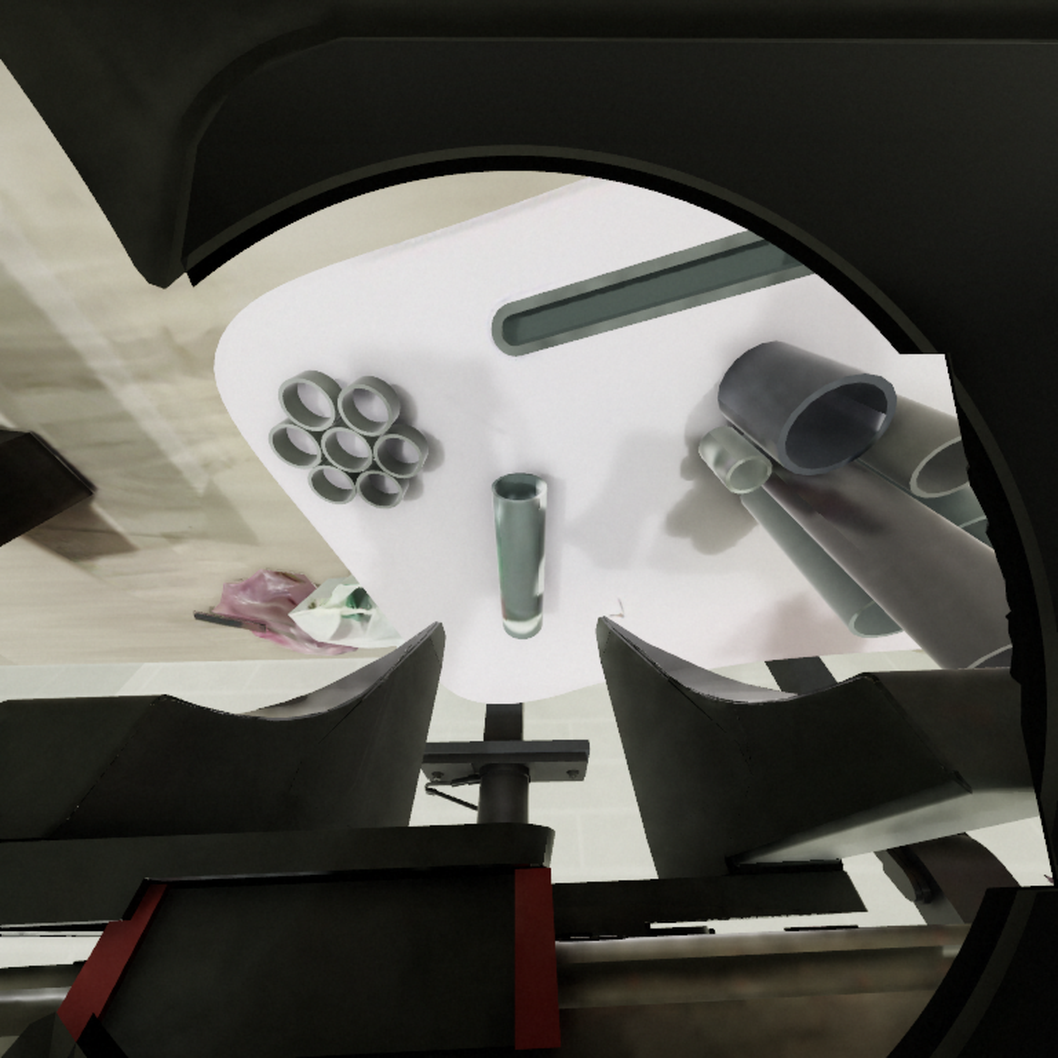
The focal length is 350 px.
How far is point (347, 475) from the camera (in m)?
0.20
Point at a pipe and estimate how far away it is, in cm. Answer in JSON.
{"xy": [526, 507], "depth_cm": 19.1}
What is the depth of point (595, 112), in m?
0.01
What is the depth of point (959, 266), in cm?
1.2
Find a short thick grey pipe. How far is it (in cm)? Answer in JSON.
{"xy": [817, 416], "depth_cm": 16.4}
